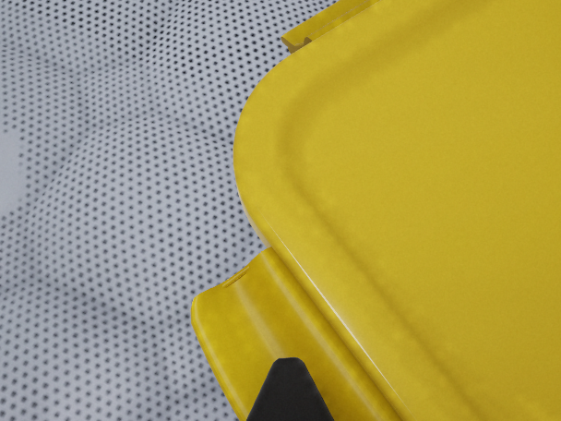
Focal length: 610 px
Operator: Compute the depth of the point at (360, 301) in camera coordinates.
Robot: 13.0 centimeters from the camera.
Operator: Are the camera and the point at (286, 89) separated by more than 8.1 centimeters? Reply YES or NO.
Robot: YES
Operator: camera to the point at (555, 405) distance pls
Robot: It's about 12.3 centimeters away.
